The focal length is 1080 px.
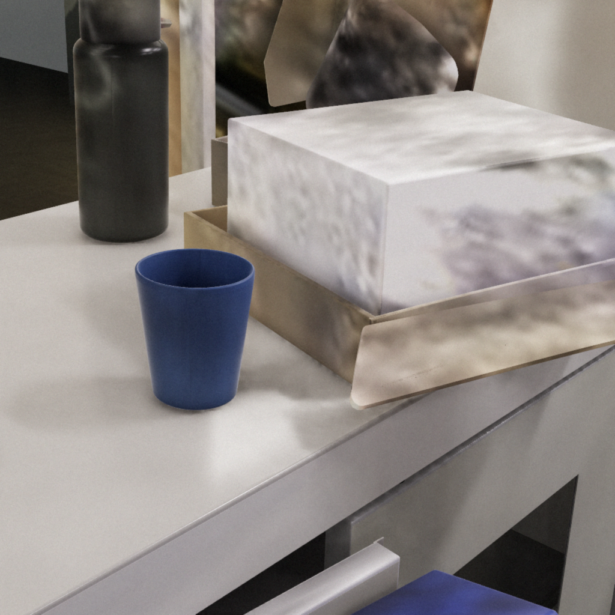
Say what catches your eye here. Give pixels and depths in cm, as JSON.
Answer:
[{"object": "brown packaging", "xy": [495, 328], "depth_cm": 66.4}, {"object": "blue cup", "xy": [181, 310], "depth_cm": 61.1}, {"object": "black bottle", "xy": [130, 175], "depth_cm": 88.1}]

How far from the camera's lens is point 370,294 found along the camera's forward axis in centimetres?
66.7

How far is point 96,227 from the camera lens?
35.49 inches

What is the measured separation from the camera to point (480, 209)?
0.681 meters

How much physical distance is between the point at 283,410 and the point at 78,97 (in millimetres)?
364

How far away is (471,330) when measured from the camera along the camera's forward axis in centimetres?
65.8

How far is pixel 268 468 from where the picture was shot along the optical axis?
58.5cm

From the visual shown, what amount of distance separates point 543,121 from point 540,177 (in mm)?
111

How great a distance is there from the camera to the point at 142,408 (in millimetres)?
644

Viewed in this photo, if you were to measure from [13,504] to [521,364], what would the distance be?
30.5 centimetres

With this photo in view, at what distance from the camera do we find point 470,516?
2.544 feet

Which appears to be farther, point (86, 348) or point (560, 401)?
point (560, 401)

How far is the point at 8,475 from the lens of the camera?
571 millimetres

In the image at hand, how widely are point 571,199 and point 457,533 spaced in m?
0.247

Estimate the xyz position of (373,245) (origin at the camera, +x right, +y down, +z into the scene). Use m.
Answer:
(0.040, -0.038, 0.654)

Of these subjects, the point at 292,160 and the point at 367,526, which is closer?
the point at 367,526

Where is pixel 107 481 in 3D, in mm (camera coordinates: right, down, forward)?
(-105, 91, 569)

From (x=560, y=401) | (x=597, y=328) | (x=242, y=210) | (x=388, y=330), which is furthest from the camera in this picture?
(x=560, y=401)
